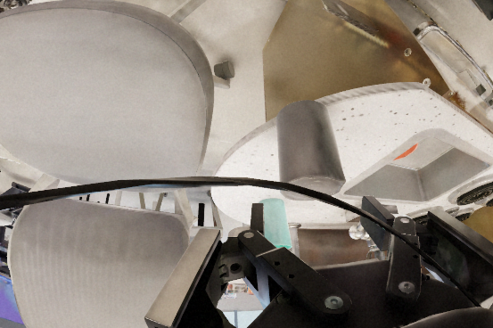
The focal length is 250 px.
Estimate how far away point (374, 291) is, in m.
0.074
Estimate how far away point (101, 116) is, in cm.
29.3
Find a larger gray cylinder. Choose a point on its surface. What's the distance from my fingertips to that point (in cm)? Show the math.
Where the fingertips would meet: at (312, 206), depth ≈ 16.7 cm
Larger gray cylinder: at (313, 161), depth ≈ 15.1 cm
Forward = object depth - fingertip depth = 15.1 - 16.7 = -1.6 cm
Right of the fingertips ≈ -0.3 cm
Down from the fingertips ≈ -3.0 cm
Distance = sqrt(forward^2 + right^2 + down^2) = sqrt((-1.6)^2 + (-0.3)^2 + (-3.0)^2) = 3.4 cm
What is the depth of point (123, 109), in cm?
28.8
